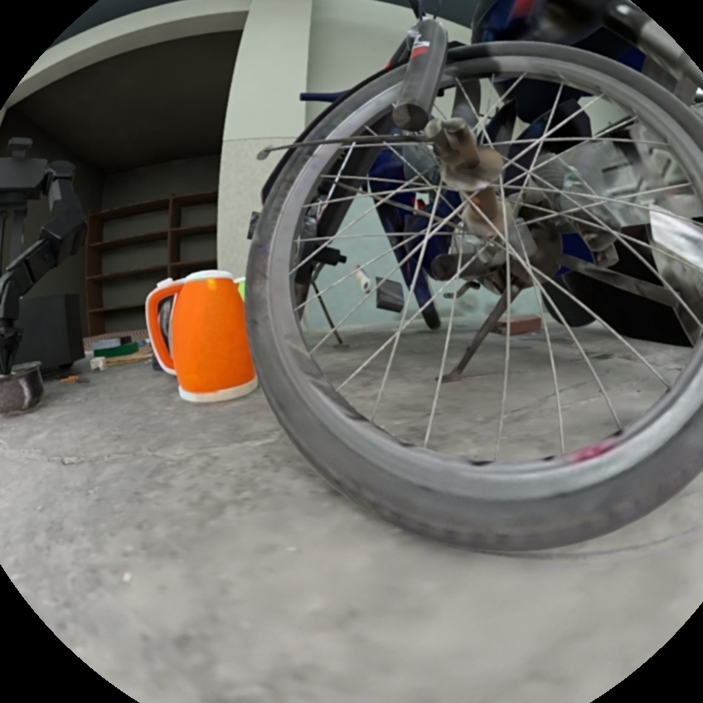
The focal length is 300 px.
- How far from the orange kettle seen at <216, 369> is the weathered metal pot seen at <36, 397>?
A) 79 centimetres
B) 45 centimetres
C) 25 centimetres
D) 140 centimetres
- B
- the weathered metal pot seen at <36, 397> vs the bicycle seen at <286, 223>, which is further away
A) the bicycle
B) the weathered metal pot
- B
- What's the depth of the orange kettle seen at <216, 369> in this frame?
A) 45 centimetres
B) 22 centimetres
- A
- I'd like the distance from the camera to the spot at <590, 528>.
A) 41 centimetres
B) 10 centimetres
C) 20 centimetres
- B
